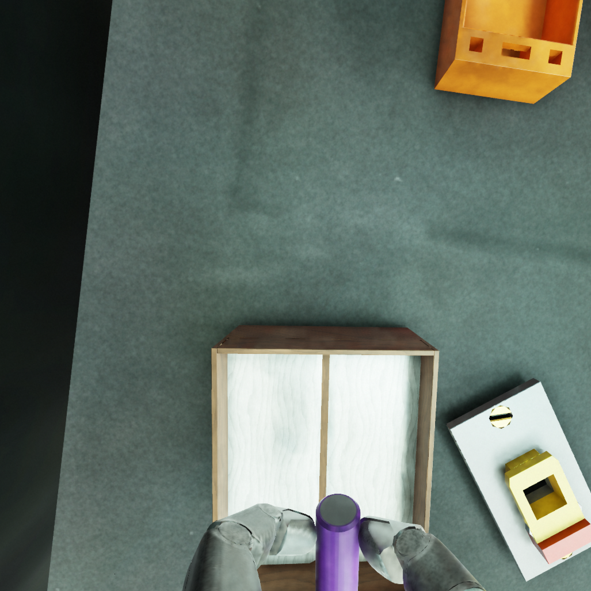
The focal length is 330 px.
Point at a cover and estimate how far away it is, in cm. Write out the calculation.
Position in the image: (515, 442)
Opposite edges: (491, 399), (570, 557)
Apparent span = √((570 − 491)² + (557 − 399)²) = 177 px
True span ≈ 12.1 cm
Depth = focal length × true span / apparent span = 330 × 12.1 / 177 = 22.6 cm
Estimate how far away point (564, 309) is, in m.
0.255
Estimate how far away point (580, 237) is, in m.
0.250
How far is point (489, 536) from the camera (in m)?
0.269
